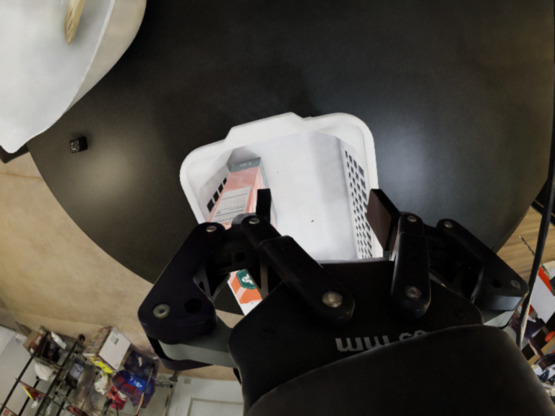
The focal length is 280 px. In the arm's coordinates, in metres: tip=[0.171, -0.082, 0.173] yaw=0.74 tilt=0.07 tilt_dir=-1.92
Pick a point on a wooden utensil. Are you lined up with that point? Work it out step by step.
Wooden utensil: pixel (71, 19)
Going straight down, the gripper lands at: (303, 128)
Error right in the image ≈ -0.314 m
Error up in the image ≈ 0.188 m
Image right, in the arm's axes = (cos(yaw), sin(yaw)) = (cos(0.74), sin(0.74)) = (0.738, 0.674)
Image up, in the arm's axes = (-sin(yaw), cos(yaw)) = (-0.674, 0.738)
Move = error right · image right + error up · image up = -0.314 · (0.738, 0.674) + 0.188 · (-0.674, 0.738) = (-0.358, -0.073) m
Goal = tip + move = (0.171, -0.082) + (-0.358, -0.073) = (-0.187, -0.155) m
Length of the move = √((-0.358)² + (-0.073)²) = 0.365 m
Lined up (within 0.02 m)? 0.365 ≥ 0.02, so no
